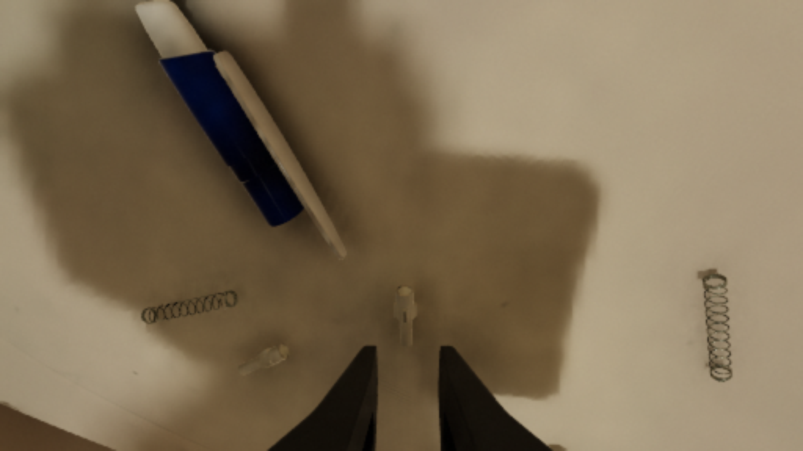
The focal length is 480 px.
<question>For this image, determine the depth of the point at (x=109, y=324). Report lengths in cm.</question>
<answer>14.1 cm.</answer>
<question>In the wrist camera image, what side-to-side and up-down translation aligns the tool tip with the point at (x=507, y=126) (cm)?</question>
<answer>2.0 cm to the right, then 5.6 cm up.</answer>
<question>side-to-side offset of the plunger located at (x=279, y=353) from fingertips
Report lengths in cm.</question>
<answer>3.5 cm to the left.</answer>
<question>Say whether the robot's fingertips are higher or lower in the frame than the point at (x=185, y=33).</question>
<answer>Lower.</answer>
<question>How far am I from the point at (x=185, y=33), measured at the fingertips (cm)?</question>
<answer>8.5 cm.</answer>
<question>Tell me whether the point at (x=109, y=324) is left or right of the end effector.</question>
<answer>Left.</answer>
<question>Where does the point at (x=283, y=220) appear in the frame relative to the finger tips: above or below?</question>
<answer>Above.</answer>
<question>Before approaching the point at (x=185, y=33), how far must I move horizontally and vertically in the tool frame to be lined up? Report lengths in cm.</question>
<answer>4.2 cm to the left, then 7.3 cm up.</answer>
